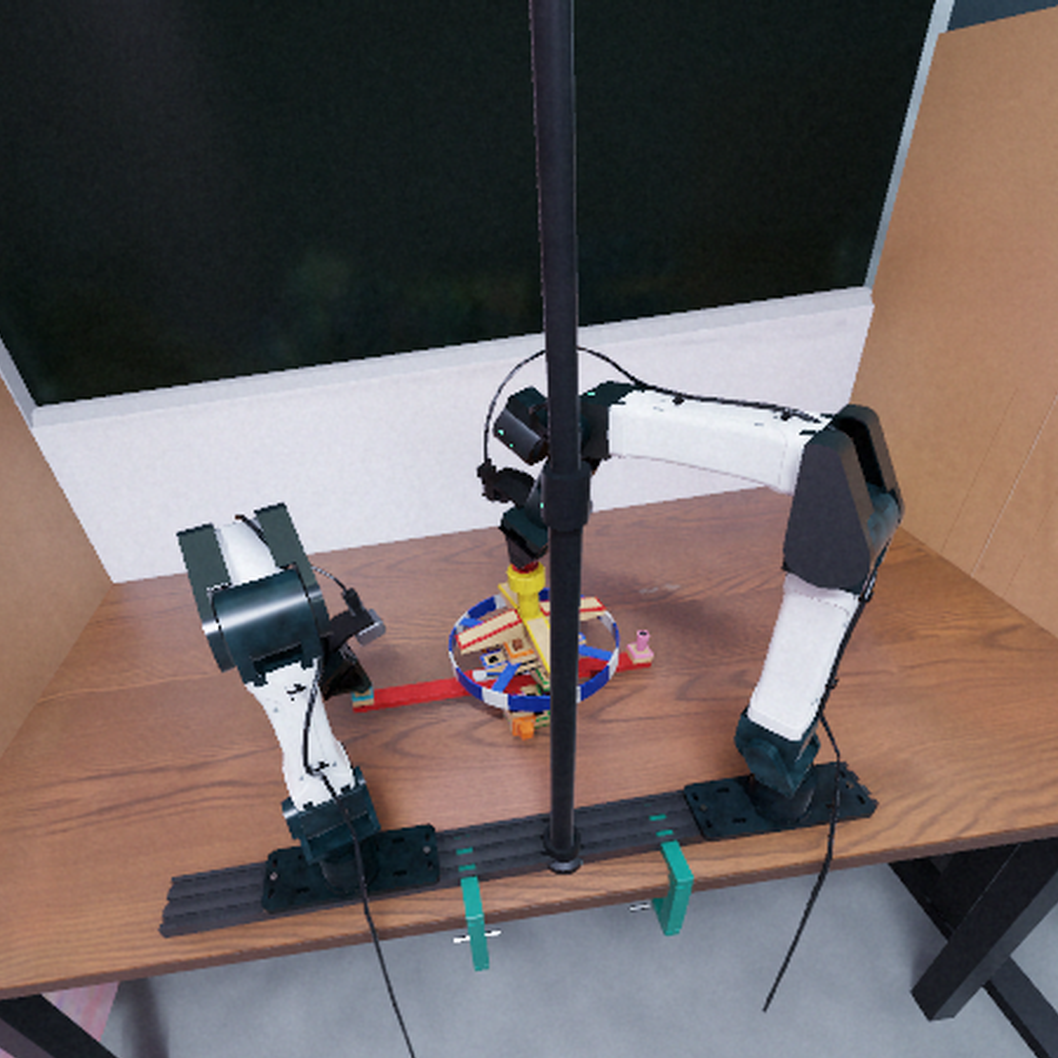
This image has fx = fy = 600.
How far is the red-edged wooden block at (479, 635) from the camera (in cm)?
86.1
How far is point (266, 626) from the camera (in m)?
0.459
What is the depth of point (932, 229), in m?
1.018
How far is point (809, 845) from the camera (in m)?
0.700
